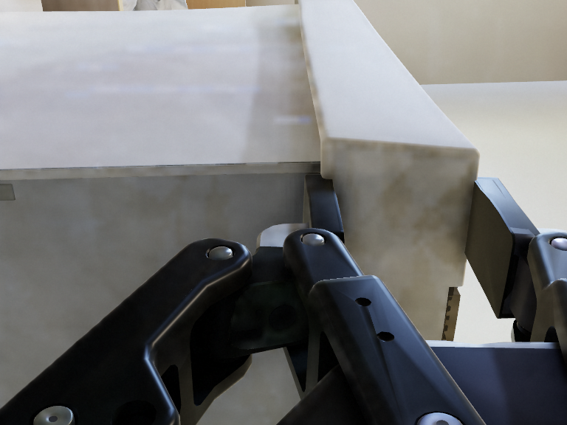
Which of pixel (375, 32) or pixel (105, 77) is the shorter distance from the camera?
Pixel (105, 77).
Depth reading at pixel (398, 297) in metres?
Around 0.177 metres.
Pixel (156, 1) or pixel (517, 387): which one is nearer the camera?
Pixel (517, 387).
Pixel (215, 37) and pixel (37, 205): which one is nearer to the camera?
Pixel (37, 205).
Next, the distance between pixel (398, 297) and pixel (375, 32). (Unit: metres)
Around 0.193 metres.
